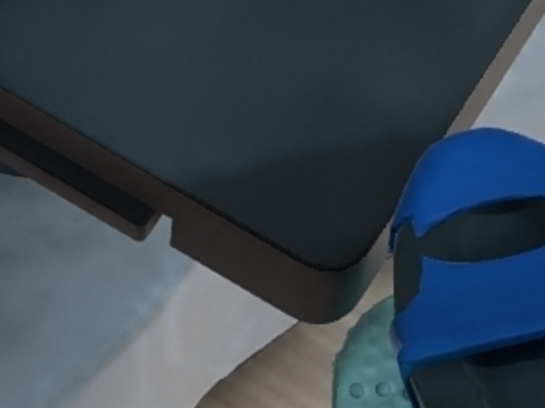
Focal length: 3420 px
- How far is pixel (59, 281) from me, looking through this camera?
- Approx. 48.1 centimetres.
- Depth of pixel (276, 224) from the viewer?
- Approx. 35.5 centimetres.
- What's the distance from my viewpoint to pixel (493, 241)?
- Approx. 33.3 centimetres.
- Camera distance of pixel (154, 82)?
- Approx. 36.0 centimetres.
